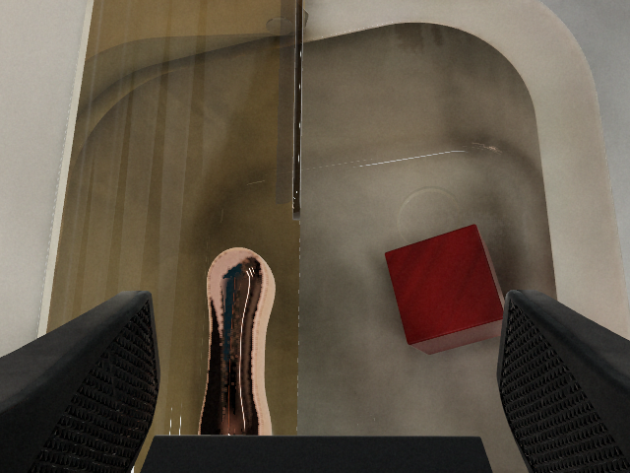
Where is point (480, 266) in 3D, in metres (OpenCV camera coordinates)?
(0.081, 0.015, 0.314)

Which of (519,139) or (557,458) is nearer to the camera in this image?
(557,458)

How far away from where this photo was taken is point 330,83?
1.099ft

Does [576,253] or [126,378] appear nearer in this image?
[126,378]

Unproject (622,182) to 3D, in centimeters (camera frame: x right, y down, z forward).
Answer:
(16.9, -2.9, 35.2)

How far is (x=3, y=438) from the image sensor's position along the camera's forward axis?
7.2cm

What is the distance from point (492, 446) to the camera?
33.6 cm

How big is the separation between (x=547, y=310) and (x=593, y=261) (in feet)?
0.398

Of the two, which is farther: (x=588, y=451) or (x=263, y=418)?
(x=263, y=418)

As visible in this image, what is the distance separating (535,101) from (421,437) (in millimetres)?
227

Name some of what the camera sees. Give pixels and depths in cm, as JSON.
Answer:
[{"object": "red block", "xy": [440, 281], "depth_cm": 32.0}]

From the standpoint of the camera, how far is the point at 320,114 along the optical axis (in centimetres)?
36.5

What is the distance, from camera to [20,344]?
0.450 ft

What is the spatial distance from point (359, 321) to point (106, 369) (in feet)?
0.932

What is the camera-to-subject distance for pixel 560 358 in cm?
9.9

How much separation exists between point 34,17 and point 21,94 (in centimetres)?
2.3

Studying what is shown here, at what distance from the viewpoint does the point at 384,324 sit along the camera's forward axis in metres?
0.375

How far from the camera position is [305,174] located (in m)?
0.421
